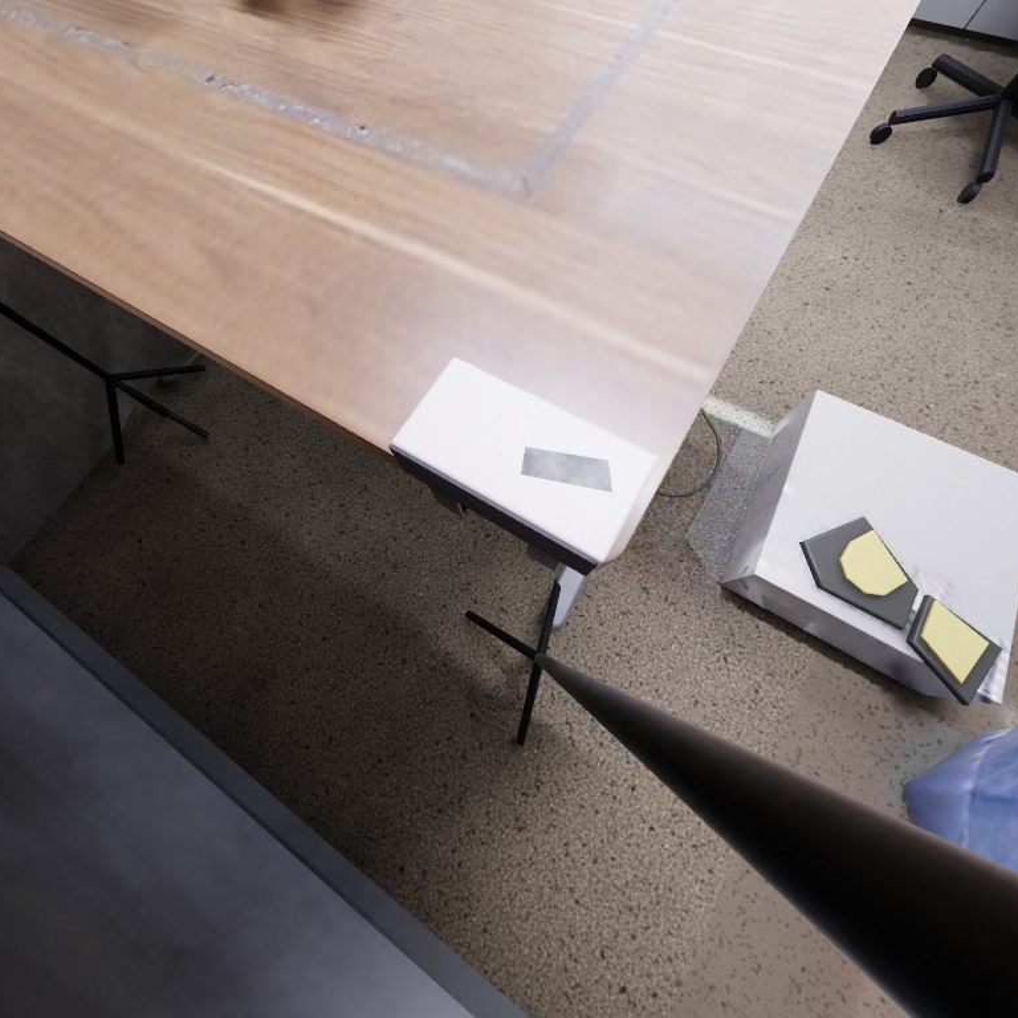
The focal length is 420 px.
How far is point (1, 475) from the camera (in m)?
1.14
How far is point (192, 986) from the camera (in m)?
0.58
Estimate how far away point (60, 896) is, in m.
0.58
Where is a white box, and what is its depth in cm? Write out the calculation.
Pixel: (894, 517)
Edges: (851, 654), (940, 440)
Apparent size = √((940 - 851)² + (654 - 440)²) = 232 px
Actual size ≈ 55.1 cm
Distance = focal length · actual size / apparent size = 420 · 55.1 / 232 = 99.8 cm
